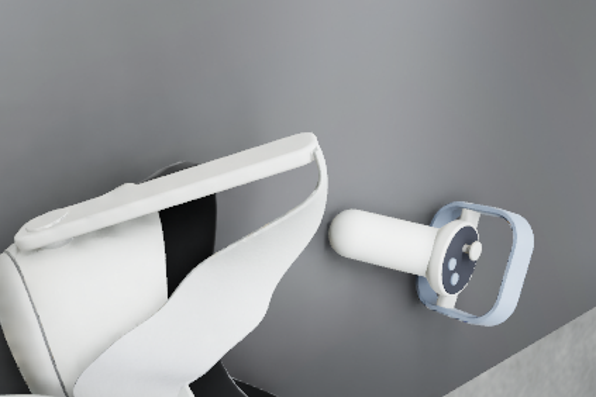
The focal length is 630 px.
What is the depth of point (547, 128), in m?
0.547
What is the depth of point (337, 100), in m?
0.413
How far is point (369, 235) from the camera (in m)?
0.410
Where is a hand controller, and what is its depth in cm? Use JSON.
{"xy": [429, 248], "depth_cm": 43.7}
